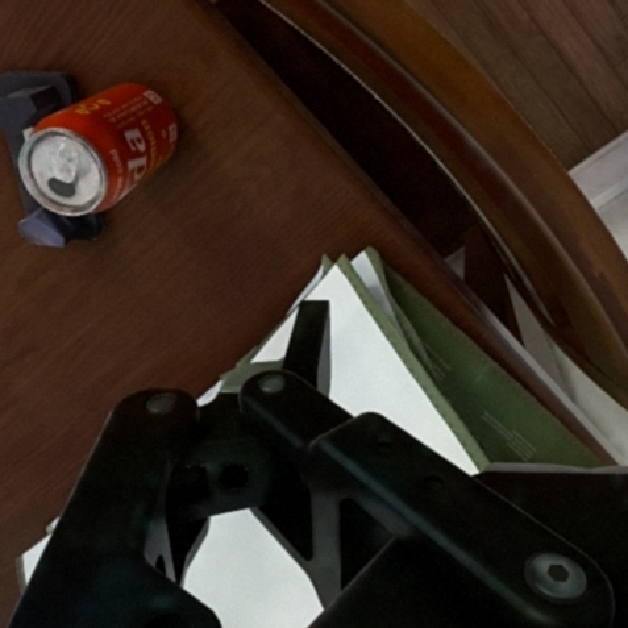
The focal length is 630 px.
[request] Give your best guess for how wide the red soda can at pixel (105, 140) is. Give it in centimetres. Digits only.
[reply] 6.6
